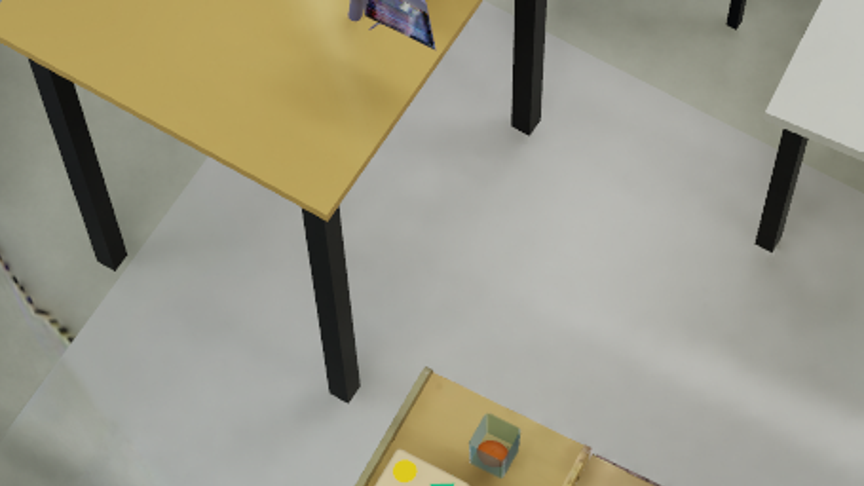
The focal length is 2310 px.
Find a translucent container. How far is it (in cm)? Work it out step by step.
Pixel: (492, 426)
Opposite edges: (482, 469), (506, 421)
Span in the image = √((506 - 482)² + (469 - 421)²) = 54 px
Actual span ≈ 8.3 cm
Depth = focal length × actual span / span in the image = 2310 × 8.3 / 54 = 355.1 cm
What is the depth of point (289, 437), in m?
4.563
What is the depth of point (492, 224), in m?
4.732
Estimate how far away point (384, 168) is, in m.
4.794
